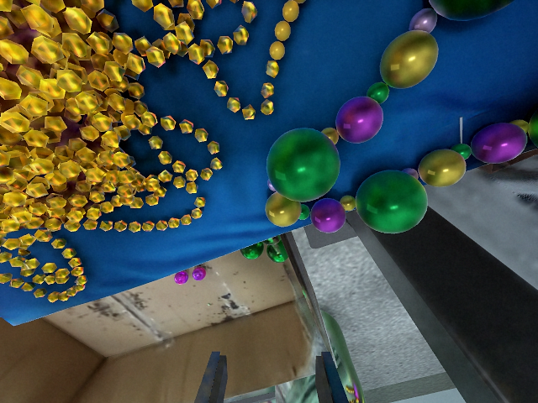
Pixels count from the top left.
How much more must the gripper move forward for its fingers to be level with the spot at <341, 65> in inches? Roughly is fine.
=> 3
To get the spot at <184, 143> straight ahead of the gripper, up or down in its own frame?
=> up
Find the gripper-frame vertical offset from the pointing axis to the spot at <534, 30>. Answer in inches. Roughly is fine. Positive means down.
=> -7
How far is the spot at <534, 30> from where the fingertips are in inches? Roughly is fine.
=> 10
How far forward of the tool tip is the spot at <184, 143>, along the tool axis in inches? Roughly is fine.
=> 3
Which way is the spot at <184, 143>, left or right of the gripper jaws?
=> left
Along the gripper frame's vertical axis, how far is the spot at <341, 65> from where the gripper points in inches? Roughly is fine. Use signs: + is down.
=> -6
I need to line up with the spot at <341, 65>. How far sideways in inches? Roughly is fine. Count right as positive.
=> +2
